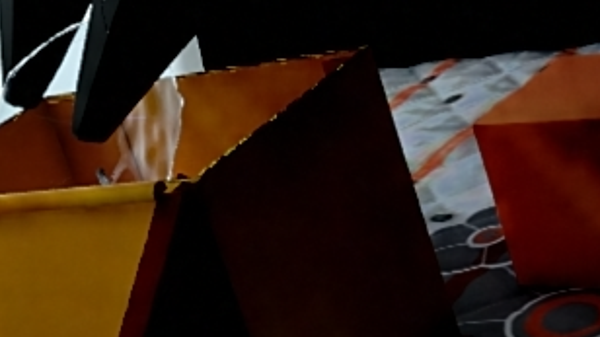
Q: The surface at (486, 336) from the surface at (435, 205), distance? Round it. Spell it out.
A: twelve centimetres
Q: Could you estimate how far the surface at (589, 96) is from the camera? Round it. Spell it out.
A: forty-three centimetres
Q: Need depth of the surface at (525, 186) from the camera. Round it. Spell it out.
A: forty-three centimetres
